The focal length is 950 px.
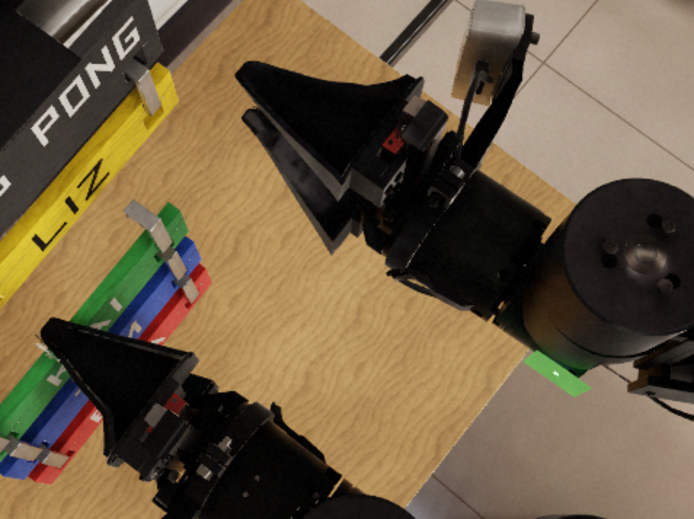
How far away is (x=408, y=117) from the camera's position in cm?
37.3

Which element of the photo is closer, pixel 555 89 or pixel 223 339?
pixel 223 339

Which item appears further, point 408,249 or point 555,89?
point 555,89

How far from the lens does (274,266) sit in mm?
732

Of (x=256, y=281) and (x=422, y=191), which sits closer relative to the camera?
(x=422, y=191)

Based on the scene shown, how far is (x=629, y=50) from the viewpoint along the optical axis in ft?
4.914

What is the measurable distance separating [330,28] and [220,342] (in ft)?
0.912

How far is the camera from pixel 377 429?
703mm

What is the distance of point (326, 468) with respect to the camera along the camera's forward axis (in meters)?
0.448

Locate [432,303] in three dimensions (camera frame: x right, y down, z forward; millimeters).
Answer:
(65, 33, 730)

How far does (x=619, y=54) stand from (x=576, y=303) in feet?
4.049

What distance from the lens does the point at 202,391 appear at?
1.616ft

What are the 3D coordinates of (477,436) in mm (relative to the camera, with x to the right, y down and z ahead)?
(179, 244, 1331)

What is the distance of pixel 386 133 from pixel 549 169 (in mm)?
1084

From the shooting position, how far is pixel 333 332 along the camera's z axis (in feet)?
2.364

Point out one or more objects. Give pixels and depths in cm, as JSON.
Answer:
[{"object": "green slat", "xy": [19, 419], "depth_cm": 45.9}, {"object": "yellow slat", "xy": [53, 223], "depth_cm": 45.3}, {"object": "black ping pong sign", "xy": [6, 133], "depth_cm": 36.9}]

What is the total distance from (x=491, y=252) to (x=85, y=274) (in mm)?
405

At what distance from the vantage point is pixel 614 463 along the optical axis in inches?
52.37
